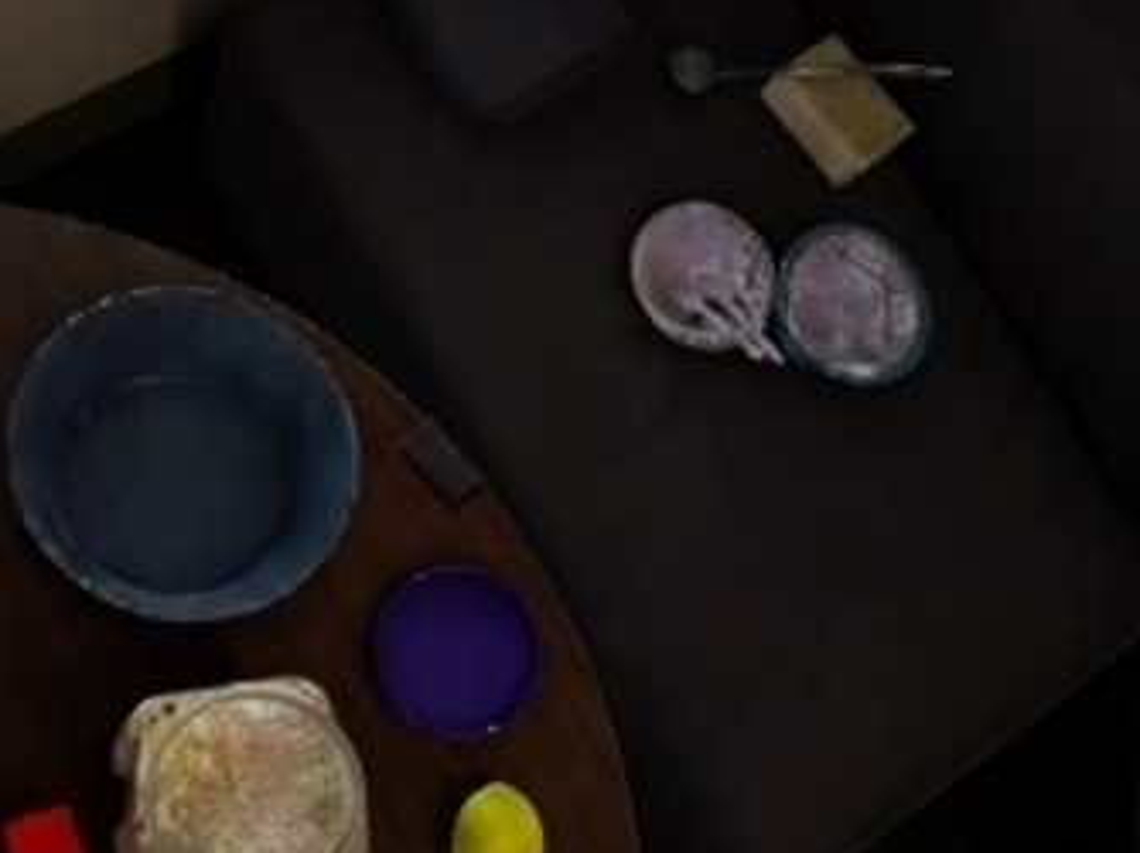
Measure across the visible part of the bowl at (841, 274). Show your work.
True size ~ 15.3 cm
Edges: (853, 235), (853, 375)
Size in pixels = 375 - 235 = 140 px
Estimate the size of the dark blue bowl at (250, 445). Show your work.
True size ~ 17.4 cm
Edges: (7, 453), (357, 453)
Size in pixels = 357 - 7 = 350 px
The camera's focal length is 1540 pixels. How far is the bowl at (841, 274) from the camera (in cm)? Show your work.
Depth = focal length * true size / size in pixels = 1540 * 15.3 / 140 = 168.3 cm
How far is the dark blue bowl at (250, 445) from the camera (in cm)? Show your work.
Depth = focal length * true size / size in pixels = 1540 * 17.4 / 350 = 76.6 cm
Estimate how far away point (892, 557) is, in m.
1.680
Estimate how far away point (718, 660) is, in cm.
160.2
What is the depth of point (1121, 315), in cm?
163.4
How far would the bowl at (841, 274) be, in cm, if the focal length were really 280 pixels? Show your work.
Depth = focal length * true size / size in pixels = 280 * 15.3 / 140 = 30.6 cm
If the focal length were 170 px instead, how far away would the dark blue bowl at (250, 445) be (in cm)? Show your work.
Depth = focal length * true size / size in pixels = 170 * 17.4 / 350 = 8.5 cm
